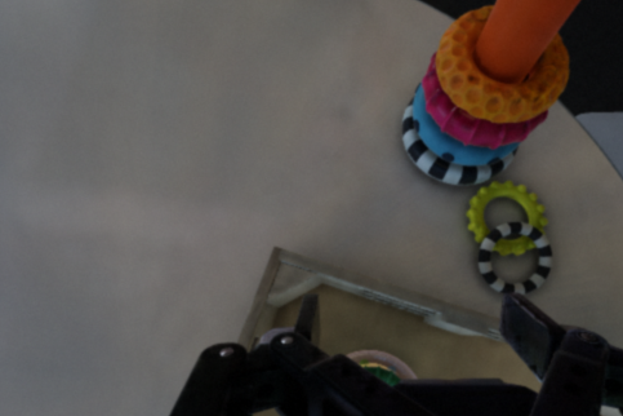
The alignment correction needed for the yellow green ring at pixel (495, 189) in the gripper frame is 0.102 m to the right and 0.039 m up.
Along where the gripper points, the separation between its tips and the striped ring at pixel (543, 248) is 0.105 m.
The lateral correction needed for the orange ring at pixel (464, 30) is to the right.
